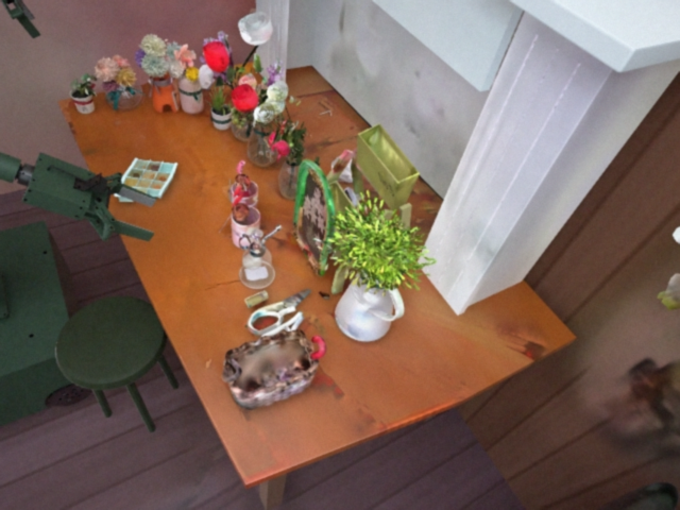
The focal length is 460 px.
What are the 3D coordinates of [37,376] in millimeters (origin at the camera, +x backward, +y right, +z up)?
(-1307, -858, -345)

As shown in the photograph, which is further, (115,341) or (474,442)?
(474,442)

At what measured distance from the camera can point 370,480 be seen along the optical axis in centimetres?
148.5

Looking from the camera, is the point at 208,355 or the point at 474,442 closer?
the point at 208,355

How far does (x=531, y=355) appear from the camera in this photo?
100.0 centimetres

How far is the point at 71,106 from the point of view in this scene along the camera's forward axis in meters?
1.32

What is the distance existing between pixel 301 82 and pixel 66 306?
103.0 cm

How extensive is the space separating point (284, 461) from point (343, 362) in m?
0.22

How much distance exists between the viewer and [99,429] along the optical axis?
1.47 meters

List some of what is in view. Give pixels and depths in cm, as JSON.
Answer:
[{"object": "white handled scissors", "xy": [255, 315], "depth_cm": 95.3}, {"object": "clear glass vase", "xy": [299, 153], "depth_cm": 108.0}, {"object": "orange pot", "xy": [166, 95], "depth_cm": 131.4}, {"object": "light blue tray", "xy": [170, 169], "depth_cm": 120.1}, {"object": "brown wicker basket", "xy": [259, 386], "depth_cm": 82.2}]

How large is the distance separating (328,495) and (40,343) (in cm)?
96.4

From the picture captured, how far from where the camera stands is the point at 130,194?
916mm

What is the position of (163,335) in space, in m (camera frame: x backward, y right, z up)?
(-1.241, -0.477, -0.216)

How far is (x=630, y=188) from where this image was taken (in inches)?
34.55

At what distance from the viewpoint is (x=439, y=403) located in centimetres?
90.2

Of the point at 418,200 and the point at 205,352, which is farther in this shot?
the point at 418,200

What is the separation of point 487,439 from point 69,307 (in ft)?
4.69

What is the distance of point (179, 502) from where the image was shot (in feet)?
4.51
